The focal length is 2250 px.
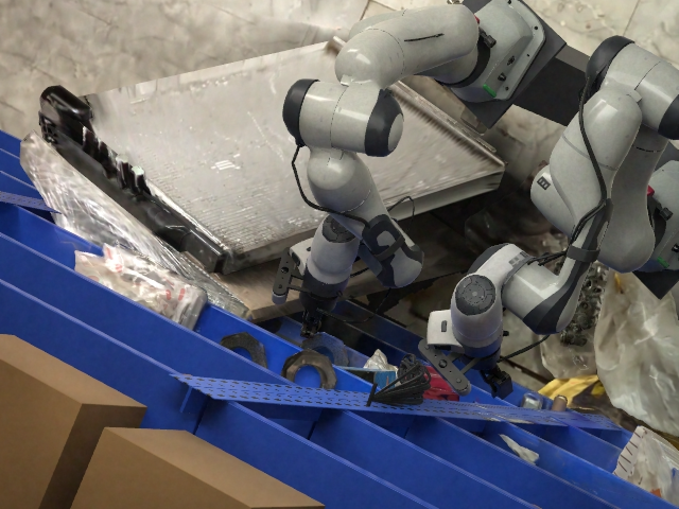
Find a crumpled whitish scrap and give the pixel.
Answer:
(525, 456)

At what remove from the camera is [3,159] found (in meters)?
5.42

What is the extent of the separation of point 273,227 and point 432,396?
54.6 cm

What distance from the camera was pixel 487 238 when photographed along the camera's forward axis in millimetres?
5292

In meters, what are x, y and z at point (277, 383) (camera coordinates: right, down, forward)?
(-0.106, 0.220, 3.836)

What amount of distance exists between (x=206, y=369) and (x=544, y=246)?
154.1 cm

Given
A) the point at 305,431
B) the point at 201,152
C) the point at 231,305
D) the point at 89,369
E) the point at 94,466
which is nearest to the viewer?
the point at 94,466

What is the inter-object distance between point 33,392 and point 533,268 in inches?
36.28

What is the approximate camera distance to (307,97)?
394.6cm

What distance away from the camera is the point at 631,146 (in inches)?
153.09

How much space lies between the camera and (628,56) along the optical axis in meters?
3.77

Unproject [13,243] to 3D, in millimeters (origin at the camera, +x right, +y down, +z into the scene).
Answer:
(-593, -20, 4092)

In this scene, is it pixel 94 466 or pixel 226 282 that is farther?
pixel 226 282

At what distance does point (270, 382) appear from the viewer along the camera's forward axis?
12.607ft

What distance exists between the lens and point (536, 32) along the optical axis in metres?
4.47

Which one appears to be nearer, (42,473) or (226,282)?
(42,473)

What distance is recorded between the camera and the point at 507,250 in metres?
3.82

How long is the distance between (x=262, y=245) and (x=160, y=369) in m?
1.23
